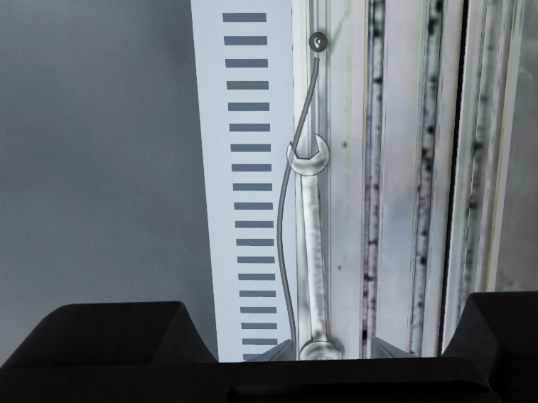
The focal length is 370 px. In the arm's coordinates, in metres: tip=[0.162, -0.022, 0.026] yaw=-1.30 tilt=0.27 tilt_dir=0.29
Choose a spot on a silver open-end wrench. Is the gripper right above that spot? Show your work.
Silver open-end wrench: at (308, 185)
Spot straight below the gripper: (331, 279)
Gap right in the picture ≈ -0.011 m
Gap up in the picture ≈ 0.058 m
Picture right, in the arm's axes = (cos(yaw), sin(yaw)) = (cos(-1.30), sin(-1.30)) = (0.267, -0.964)
Picture up, in the arm's axes = (-sin(yaw), cos(yaw)) = (0.964, 0.267)
Move = gap right × picture right + gap up × picture up = -0.011 × (0.267, -0.964) + 0.058 × (0.964, 0.267) = (0.053, 0.026) m
New position = tip + move = (0.162, -0.022) + (0.053, 0.026) = (0.215, 0.004) m
Distance to move = √(0.053² + 0.026²) = 0.059 m
Lined up (within 0.02 m)? 0.059 ≥ 0.02, so no
